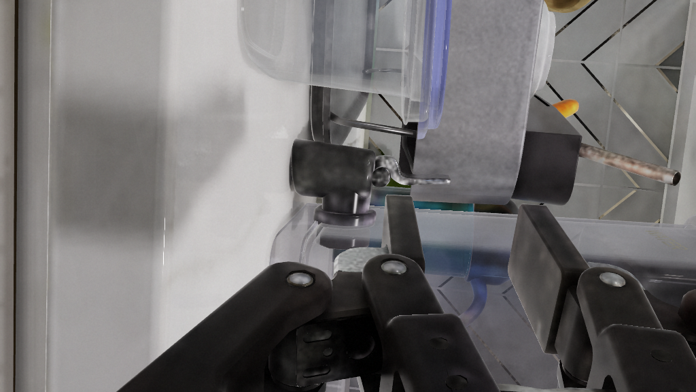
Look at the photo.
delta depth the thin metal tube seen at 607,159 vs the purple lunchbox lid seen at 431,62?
Behind the purple lunchbox lid seen at 431,62, at a greater camera distance, sits the thin metal tube seen at 607,159, by 6.4 inches.

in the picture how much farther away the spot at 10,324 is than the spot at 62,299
The difference in camera distance, the spot at 10,324 minus the spot at 62,299, is 1.3 inches.

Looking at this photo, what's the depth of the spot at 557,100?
Relative to the camera, the spot at 557,100 sits at a depth of 30.6 inches.

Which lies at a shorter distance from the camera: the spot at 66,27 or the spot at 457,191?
Of the spot at 457,191 and the spot at 66,27, the one nearer the lens is the spot at 66,27.

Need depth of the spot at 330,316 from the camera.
In camera coordinates, the spot at 330,316 has a depth of 4.6 inches.

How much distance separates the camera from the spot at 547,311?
From the lens, the spot at 547,311 is about 5.6 inches away.

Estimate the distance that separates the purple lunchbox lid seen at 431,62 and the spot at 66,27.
The Euclidean distance from the purple lunchbox lid seen at 431,62 to the spot at 66,27 measures 4.2 inches.

